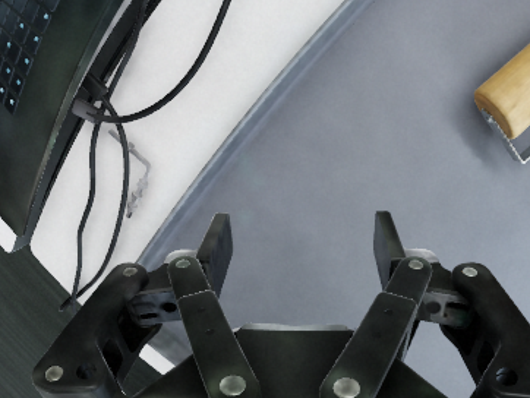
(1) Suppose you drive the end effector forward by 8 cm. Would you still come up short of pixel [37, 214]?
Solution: Yes
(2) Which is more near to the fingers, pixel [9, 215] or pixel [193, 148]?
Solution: My pick is pixel [193, 148].
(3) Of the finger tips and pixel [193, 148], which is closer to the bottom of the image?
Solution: The finger tips are closer to the bottom edge than pixel [193, 148].
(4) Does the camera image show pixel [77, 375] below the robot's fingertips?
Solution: Yes.
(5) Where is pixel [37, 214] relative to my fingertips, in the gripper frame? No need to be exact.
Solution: Shift 27 cm left, 7 cm down and 11 cm forward.
